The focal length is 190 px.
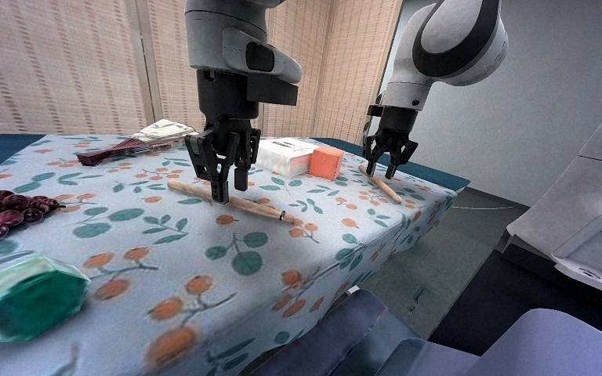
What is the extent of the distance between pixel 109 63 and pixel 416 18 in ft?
2.870

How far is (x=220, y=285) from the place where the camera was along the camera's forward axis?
7.24 inches

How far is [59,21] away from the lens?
512 mm

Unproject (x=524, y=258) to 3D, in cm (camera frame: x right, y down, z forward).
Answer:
(32.8, 10.3, 27.7)

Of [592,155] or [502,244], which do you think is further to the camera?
[502,244]

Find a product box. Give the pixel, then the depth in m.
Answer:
(299, 166), 0.483 m

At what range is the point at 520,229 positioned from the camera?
310 millimetres

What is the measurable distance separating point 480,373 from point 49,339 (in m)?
0.423

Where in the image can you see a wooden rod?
(237, 204)

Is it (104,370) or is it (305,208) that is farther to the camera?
(305,208)

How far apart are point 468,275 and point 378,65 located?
1.487 meters

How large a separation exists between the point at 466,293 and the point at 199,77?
1.807 feet

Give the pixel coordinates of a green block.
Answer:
[63,300]

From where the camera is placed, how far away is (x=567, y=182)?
0.888ft

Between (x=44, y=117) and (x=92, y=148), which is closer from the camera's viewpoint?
(x=92, y=148)

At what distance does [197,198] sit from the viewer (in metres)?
0.320

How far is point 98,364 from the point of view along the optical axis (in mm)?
122

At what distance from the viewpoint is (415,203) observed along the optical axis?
0.434m

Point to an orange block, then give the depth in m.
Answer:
[327,169], 0.482 m

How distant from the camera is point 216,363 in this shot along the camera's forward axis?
0.550 feet

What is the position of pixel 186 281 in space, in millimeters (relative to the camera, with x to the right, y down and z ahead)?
(-111, 91, 183)
